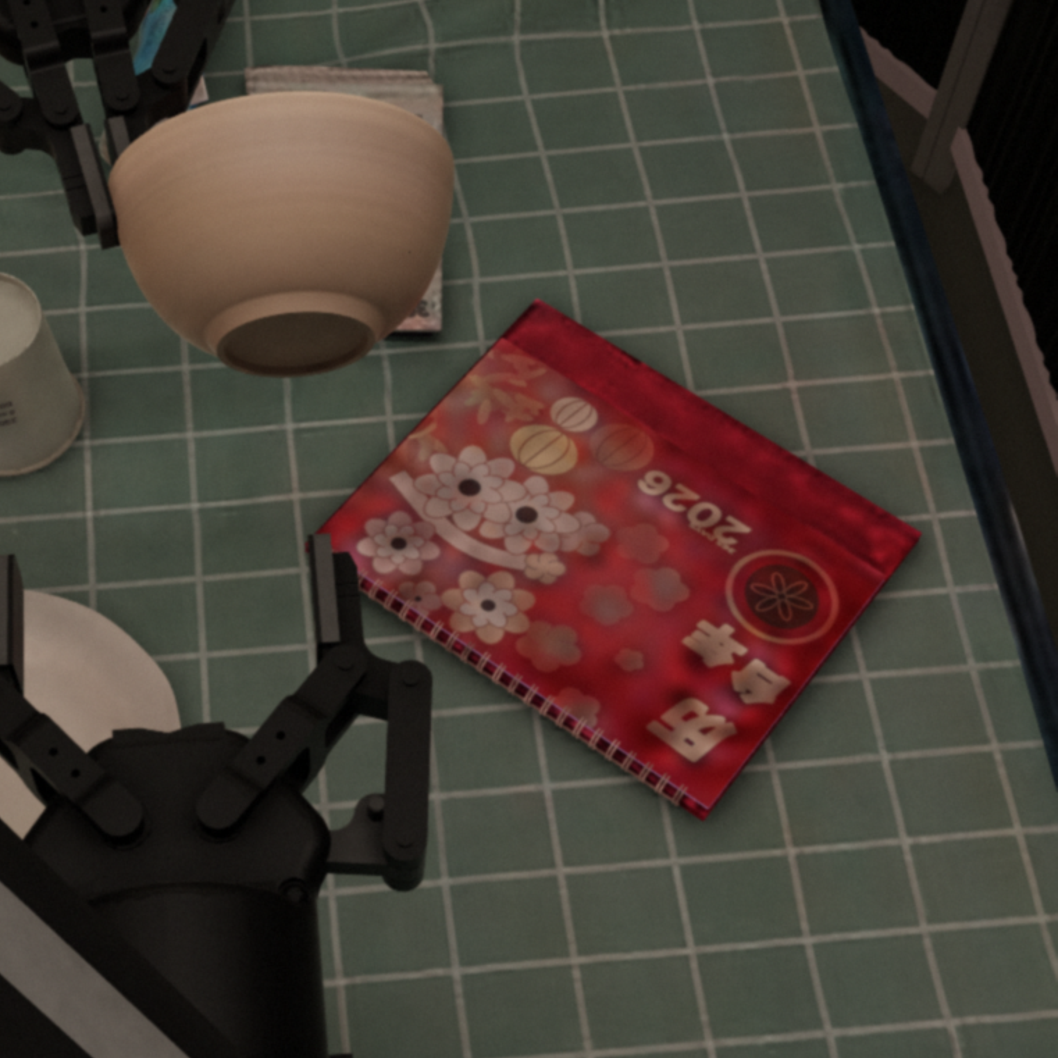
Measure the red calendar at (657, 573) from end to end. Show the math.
True size ≈ 21.3 cm
Edges: (426, 415), (811, 678)
Size in pixels = sqrt((811 - 426)^2 + (678 - 415)^2) = 466 px
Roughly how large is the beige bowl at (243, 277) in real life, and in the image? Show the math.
True size ≈ 10.8 cm
Edges: (128, 265), (453, 200)
Size in pixels = sqrt((453 - 128)^2 + (265 - 200)^2) = 331 px
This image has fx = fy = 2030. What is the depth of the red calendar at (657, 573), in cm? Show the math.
Depth = focal length * true size / size in pixels = 2030 * 21.3 / 466 = 92.8 cm
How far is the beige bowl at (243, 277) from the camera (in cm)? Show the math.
Depth = focal length * true size / size in pixels = 2030 * 10.8 / 331 = 66.2 cm
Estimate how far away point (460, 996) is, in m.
0.82
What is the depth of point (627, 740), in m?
0.86
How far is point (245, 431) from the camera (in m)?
0.96
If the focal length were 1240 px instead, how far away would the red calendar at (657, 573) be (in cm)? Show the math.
Depth = focal length * true size / size in pixels = 1240 * 21.3 / 466 = 56.7 cm
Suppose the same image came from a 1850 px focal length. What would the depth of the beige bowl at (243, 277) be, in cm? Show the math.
Depth = focal length * true size / size in pixels = 1850 * 10.8 / 331 = 60.4 cm
